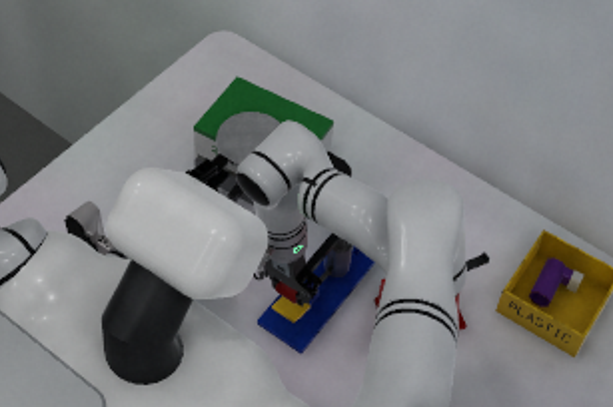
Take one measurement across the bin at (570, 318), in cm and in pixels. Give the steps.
Real span ≈ 14.0 cm
Opposite edges: (533, 332), (582, 249)
Apparent span = sqrt((582 - 533)^2 + (332 - 249)^2) = 96 px
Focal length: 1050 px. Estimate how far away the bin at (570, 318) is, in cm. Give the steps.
Depth = focal length * real span / apparent span = 1050 * 14.0 / 96 = 153.1 cm
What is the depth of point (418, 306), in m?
0.864
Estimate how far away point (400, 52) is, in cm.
160.6
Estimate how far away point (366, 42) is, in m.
1.646
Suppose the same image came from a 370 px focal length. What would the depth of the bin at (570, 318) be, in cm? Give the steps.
Depth = focal length * real span / apparent span = 370 * 14.0 / 96 = 54.0 cm
